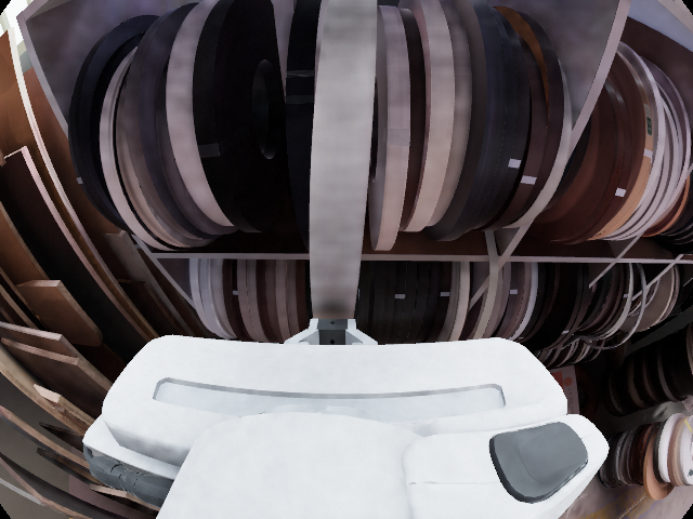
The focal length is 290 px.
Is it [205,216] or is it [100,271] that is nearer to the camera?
[205,216]

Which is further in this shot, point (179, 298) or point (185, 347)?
point (179, 298)

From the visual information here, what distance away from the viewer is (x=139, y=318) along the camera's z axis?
699 millimetres

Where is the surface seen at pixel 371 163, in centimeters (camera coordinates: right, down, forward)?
(4.3, -16.1, 47.2)

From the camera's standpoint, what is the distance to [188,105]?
0.24 metres

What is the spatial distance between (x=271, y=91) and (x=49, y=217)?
0.55m

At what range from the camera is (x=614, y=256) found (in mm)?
477

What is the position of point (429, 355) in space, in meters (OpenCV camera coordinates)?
(0.038, 0.044, 0.126)

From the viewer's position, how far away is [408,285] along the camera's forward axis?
62.3cm

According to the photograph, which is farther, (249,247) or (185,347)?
(249,247)

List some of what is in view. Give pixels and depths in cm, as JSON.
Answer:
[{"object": "dark roll", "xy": [136, 85], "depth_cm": 21.1}, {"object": "black roll", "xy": [489, 121], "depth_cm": 22.0}, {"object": "brown roll", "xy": [587, 188], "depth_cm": 30.9}]

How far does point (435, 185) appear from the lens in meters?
0.29

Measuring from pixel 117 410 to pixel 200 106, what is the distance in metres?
0.26

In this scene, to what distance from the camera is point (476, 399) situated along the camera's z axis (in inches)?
3.85

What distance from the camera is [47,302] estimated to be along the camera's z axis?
17.54 inches

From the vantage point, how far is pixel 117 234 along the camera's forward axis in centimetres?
58.6

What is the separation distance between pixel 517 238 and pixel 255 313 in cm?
56.4

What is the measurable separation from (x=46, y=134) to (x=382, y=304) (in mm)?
885
